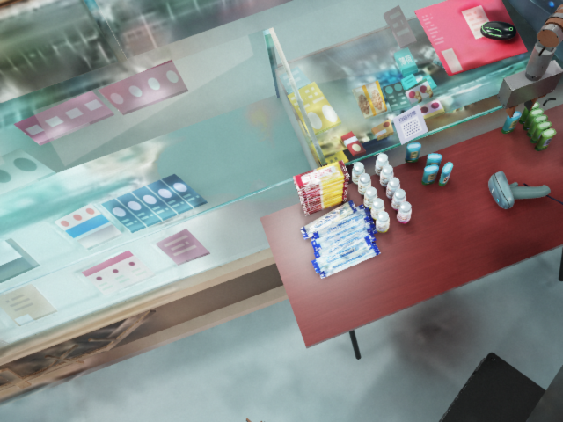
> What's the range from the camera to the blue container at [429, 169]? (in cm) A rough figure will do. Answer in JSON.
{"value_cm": 155}
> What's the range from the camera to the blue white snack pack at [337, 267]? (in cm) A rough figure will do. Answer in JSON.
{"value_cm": 154}
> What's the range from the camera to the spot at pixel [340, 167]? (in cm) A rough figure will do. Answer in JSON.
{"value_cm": 154}
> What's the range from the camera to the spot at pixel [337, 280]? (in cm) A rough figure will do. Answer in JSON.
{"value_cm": 153}
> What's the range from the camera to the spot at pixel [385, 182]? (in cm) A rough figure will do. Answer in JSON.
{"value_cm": 160}
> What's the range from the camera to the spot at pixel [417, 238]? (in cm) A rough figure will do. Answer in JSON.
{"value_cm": 155}
